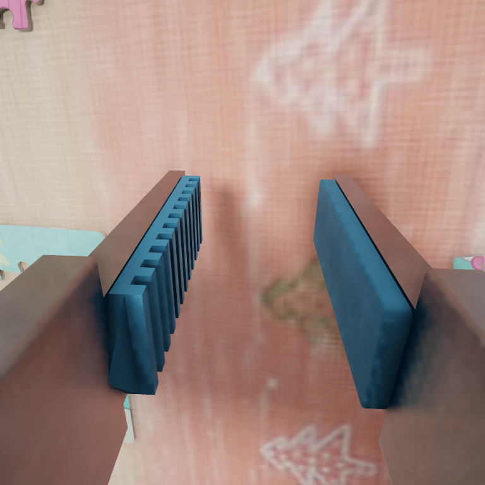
Operator: What vertical correction in the tool frame aligns the tool tip with the surface at <317, 398>? Use a full sentence.
Robot: In the wrist view, the vertical jog that puts the tool tip in line with the surface at <317, 398> is 81 millimeters down.
Operator: In this picture, how far from the camera is the surface at <317, 398>? Use a full sentence.
Robot: Along the camera's viewing axis, the surface at <317, 398> is 137 millimeters out.
Operator: Relative to where the hand is now, is the surface at <481, 200> left or right? Use a full sentence.
Robot: In the photo, the surface at <481, 200> is found to the right of the gripper.
Operator: Determine if the end effector, advanced 46 millimeters along its pointing direction, would still be short of the surface at <229, 172>. Write 1 for yes and 0 for no.
Robot: 0
Operator: Is the surface at <317, 398> to the gripper's left or to its right? Use a full sentence.
Robot: To center on the surface at <317, 398>, the arm must translate right.
Operator: Lateral offset, tool tip to the surface at <229, 172>? Use a full sentence.
Robot: The lateral move that lines the hand up with the surface at <229, 172> is 9 millimeters to the left.
Operator: How far forward is the surface at <481, 200>, measured from the fingertips along where the gripper points? Use a full sentence.
Robot: The gripper's remaining advance to be level with the surface at <481, 200> is 17 millimeters.
